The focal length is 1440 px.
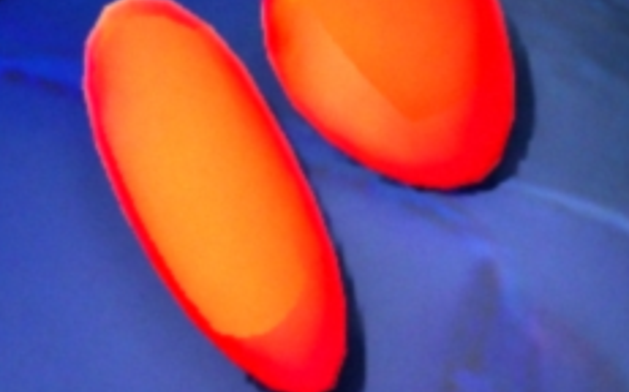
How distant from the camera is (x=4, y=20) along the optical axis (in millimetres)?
356

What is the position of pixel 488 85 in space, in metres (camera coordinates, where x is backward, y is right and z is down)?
(-0.325, 0.039, -0.025)

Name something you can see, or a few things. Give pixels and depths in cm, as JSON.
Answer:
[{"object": "long red ellipsoid", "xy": [153, 107], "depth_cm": 30.8}]

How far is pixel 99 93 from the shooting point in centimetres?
31.6

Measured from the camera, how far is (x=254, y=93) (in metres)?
0.326

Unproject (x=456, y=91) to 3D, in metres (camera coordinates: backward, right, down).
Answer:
(-0.321, 0.031, -0.023)

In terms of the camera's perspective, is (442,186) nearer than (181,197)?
No

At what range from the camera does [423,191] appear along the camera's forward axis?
1.103 ft

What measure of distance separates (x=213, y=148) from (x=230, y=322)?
0.125 ft

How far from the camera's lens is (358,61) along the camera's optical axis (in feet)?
1.054

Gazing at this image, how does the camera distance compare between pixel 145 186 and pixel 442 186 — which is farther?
pixel 442 186

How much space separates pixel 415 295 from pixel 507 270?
22mm

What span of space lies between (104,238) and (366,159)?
63 mm

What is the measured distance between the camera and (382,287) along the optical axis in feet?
1.056

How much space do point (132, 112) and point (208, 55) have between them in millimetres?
24

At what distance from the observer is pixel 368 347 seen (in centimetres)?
31.4

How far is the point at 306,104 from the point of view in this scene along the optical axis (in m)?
0.333
